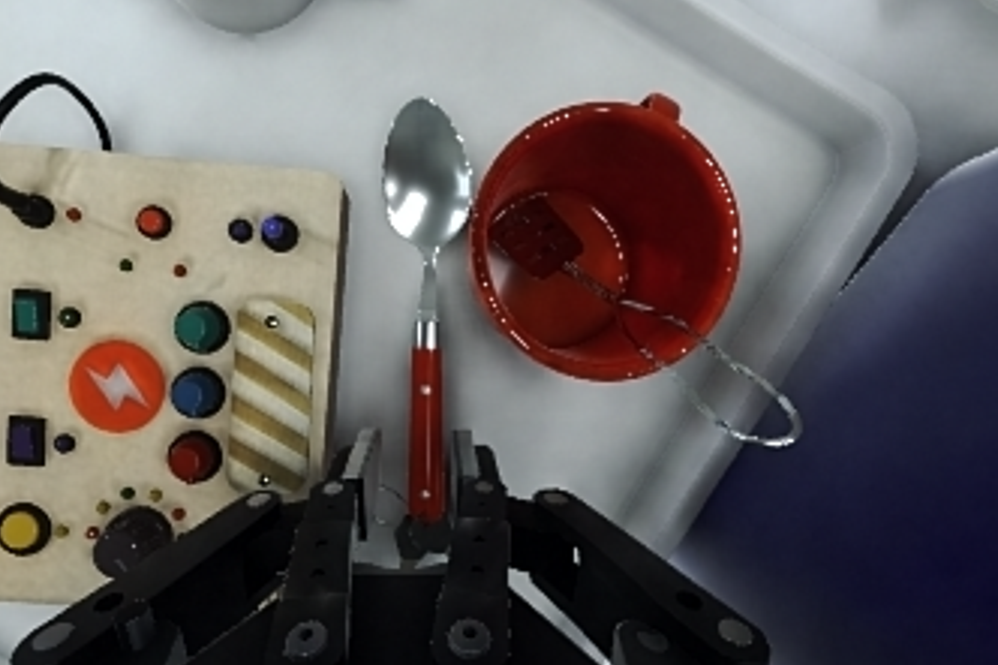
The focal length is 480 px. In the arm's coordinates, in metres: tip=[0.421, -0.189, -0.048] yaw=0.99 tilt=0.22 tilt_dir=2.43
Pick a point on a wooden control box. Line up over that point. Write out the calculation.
Wooden control box: pixel (139, 371)
Where the gripper would land: (419, 423)
Offset right in the picture ≈ -0.118 m
Offset up in the picture ≈ 0.027 m
Picture right, in the arm's axes = (cos(yaw), sin(yaw)) = (cos(0.99), sin(0.99)) = (0.549, 0.836)
Picture up, in the arm's axes = (-sin(yaw), cos(yaw)) = (-0.836, 0.549)
Move = offset right × picture right + offset up × picture up = -0.118 × (0.549, 0.836) + 0.027 × (-0.836, 0.549) = (-0.087, -0.084) m
New position = tip + move = (0.421, -0.189) + (-0.087, -0.084) = (0.334, -0.273) m
Length of the move = √((-0.087)² + (-0.084)²) = 0.121 m
Lined up before moving (within 0.02 m)? 0.121 ≥ 0.02, so no
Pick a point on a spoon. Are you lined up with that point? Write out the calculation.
Spoon: pixel (422, 173)
Where the gripper would land: (419, 423)
Offset right in the picture ≈ 0.002 m
Offset up in the picture ≈ 0.117 m
Picture right, in the arm's axes = (cos(yaw), sin(yaw)) = (cos(0.99), sin(0.99)) = (0.549, 0.836)
Picture up, in the arm's axes = (-sin(yaw), cos(yaw)) = (-0.836, 0.549)
Move = offset right × picture right + offset up × picture up = 0.002 × (0.549, 0.836) + 0.117 × (-0.836, 0.549) = (-0.097, 0.066) m
New position = tip + move = (0.421, -0.189) + (-0.097, 0.066) = (0.324, -0.123) m
Length of the move = √((-0.097)² + 0.066²) = 0.117 m
Lined up (within 0.02 m)? 0.117 ≥ 0.02, so no
